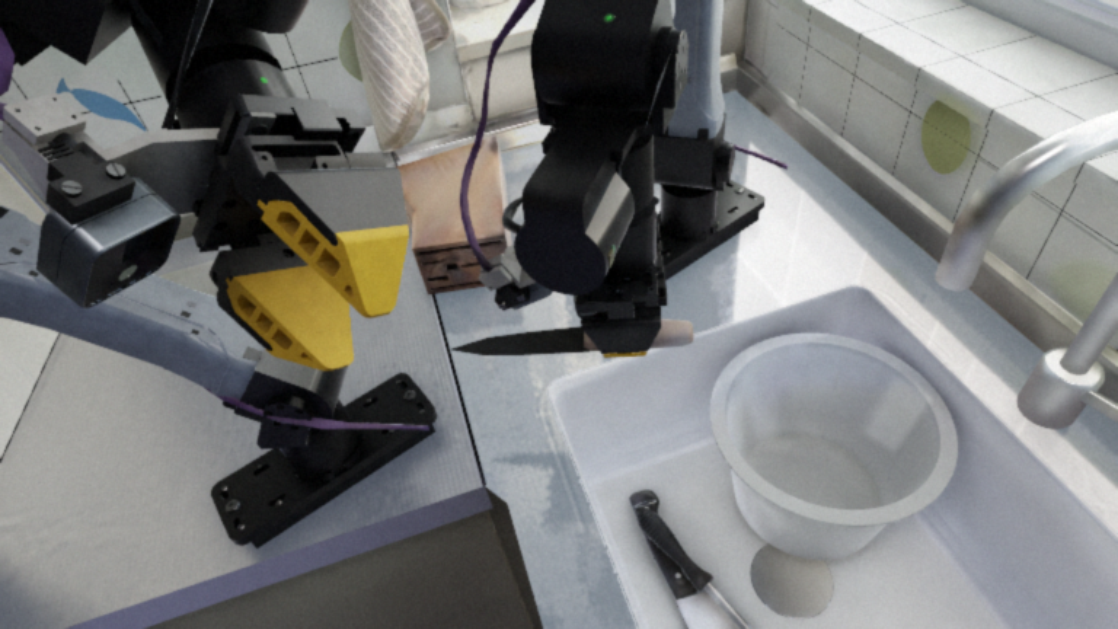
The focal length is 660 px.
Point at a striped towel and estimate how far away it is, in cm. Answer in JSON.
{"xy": [393, 34], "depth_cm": 74.4}
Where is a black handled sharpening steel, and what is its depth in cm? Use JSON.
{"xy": [652, 523], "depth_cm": 68.1}
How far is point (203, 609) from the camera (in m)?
0.597
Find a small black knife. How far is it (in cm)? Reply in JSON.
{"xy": [575, 344], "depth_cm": 56.3}
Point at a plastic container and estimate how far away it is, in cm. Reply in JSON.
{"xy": [811, 456], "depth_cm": 75.3}
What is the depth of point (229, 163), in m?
0.275
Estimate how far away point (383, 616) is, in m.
0.709
